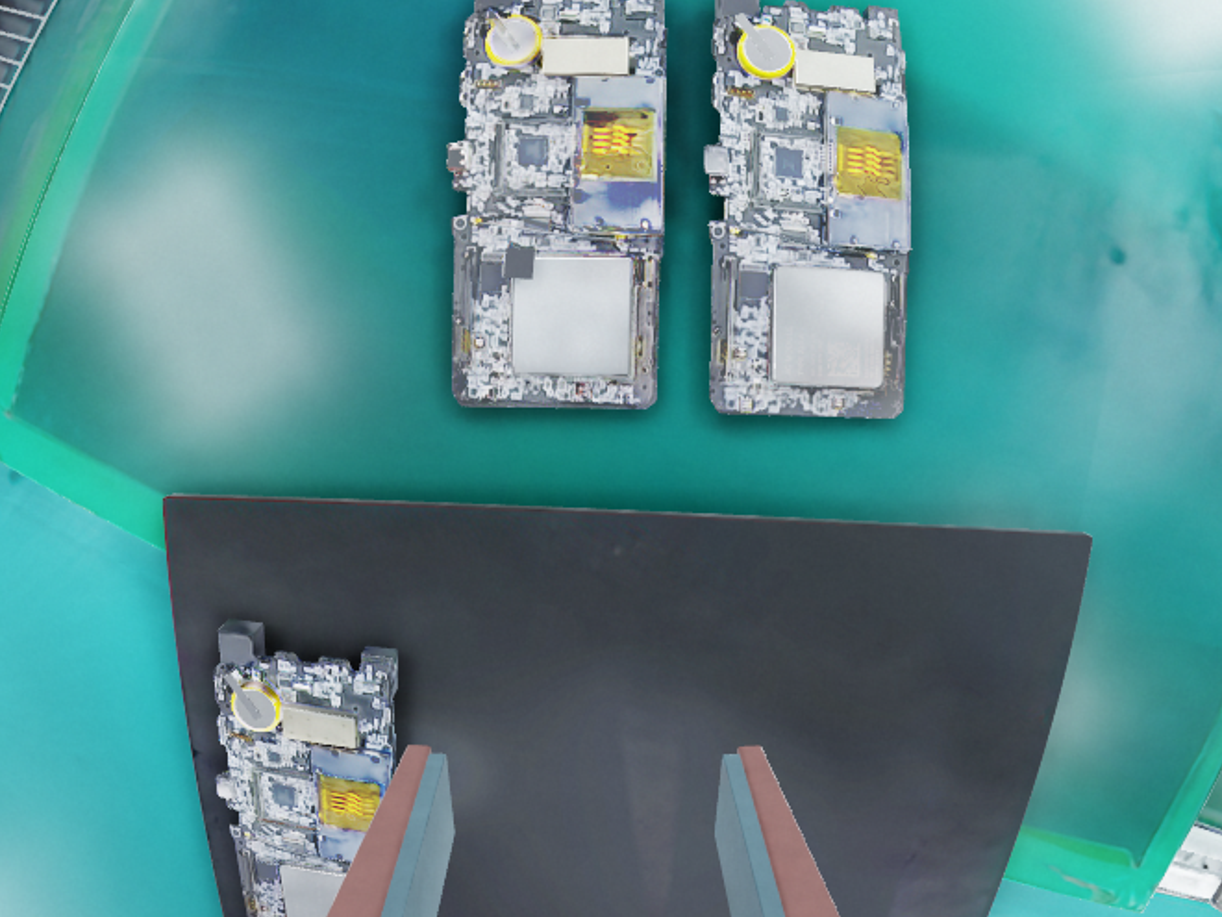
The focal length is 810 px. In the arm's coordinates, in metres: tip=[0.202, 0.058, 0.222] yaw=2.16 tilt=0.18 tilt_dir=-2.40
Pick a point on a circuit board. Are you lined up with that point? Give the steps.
Circuit board: pixel (543, 75)
Spot straight below the gripper: (596, 614)
Gap right in the picture ~ -0.020 m
Gap up in the picture ~ 0.190 m
Picture right, in the arm's axes = (cos(yaw), sin(yaw)) = (cos(2.16), sin(2.16)) = (-0.556, 0.831)
Picture up, in the arm's axes = (-sin(yaw), cos(yaw)) = (-0.831, -0.556)
Move = gap right * picture right + gap up * picture up = -0.020 * (-0.556, 0.831) + 0.190 * (-0.831, -0.556) = (-0.147, -0.122) m
New position = tip + move = (0.202, 0.058) + (-0.147, -0.122) = (0.055, -0.064) m
Length of the move = sqrt((-0.147)**2 + (-0.122)**2) = 0.191 m
Lined up (within 0.02 m)? 0.191 >= 0.02, so no
